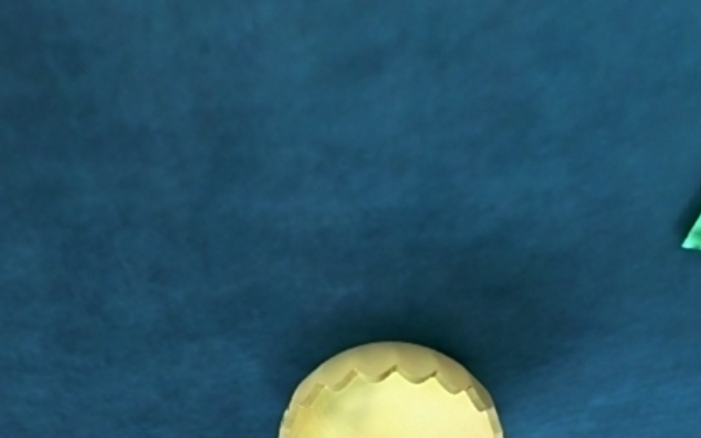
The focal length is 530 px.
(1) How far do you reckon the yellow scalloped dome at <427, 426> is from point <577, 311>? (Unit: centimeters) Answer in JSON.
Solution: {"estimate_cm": 4.6}
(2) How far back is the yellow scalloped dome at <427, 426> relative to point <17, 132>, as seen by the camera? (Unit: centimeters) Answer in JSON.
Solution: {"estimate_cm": 3.3}
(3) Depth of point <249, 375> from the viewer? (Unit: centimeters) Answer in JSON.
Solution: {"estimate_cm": 13.6}
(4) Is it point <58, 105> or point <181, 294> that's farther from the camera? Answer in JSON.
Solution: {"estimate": "point <181, 294>"}
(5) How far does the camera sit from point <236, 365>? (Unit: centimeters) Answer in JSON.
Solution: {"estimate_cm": 13.4}
